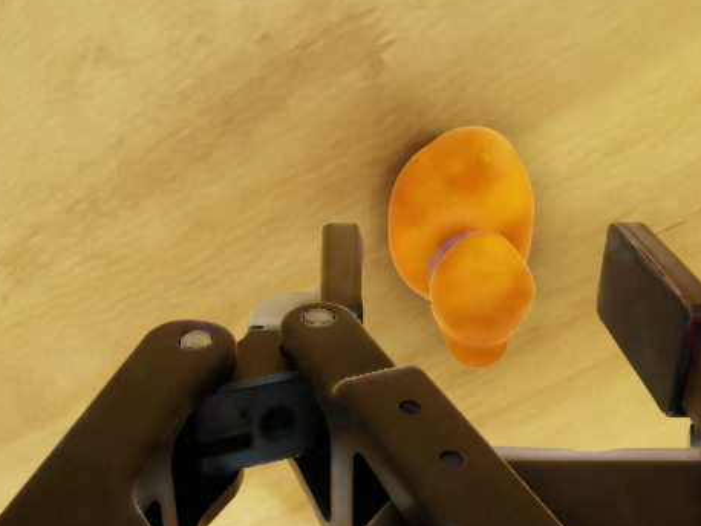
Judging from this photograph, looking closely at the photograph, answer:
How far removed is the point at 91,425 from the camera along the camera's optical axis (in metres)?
0.095

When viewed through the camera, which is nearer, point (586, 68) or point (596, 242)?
point (586, 68)

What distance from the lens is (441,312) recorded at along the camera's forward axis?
0.595 ft

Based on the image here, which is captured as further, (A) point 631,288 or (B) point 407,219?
(B) point 407,219

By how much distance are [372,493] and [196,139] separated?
13.2cm

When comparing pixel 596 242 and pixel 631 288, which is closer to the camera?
pixel 631 288

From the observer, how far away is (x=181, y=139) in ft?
0.683

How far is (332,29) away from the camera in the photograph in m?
0.198

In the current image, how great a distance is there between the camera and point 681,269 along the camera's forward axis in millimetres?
143

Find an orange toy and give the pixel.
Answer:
(440, 198)

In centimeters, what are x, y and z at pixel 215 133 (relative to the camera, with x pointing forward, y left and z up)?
(20.8, 3.6, 3.5)

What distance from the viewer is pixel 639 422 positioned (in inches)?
10.02

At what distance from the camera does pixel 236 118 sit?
0.677ft

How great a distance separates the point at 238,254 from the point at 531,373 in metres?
0.096

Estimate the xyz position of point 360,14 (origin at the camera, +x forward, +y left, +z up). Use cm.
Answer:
(19.6, -0.3, 6.3)

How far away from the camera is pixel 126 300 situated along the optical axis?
0.228 m

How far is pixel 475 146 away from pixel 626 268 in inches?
1.88

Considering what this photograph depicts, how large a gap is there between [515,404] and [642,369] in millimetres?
103
